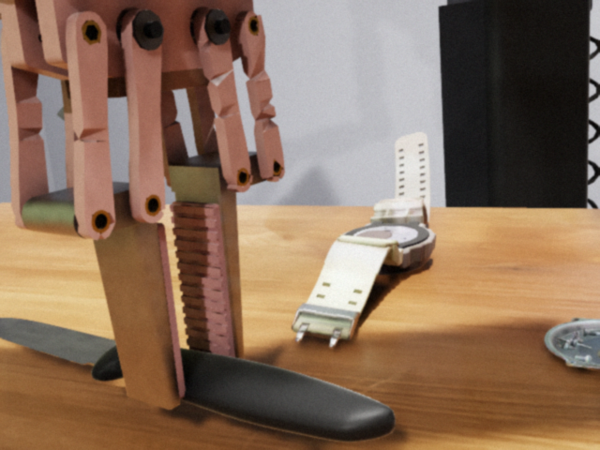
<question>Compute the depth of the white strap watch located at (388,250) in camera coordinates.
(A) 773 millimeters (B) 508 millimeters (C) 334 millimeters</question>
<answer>(C)</answer>
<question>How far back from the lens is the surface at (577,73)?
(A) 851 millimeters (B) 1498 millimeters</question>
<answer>(A)</answer>
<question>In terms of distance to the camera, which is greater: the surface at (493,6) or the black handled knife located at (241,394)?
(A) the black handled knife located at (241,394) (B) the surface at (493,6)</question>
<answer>(B)</answer>
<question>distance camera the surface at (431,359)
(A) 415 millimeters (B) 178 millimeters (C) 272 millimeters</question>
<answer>(C)</answer>
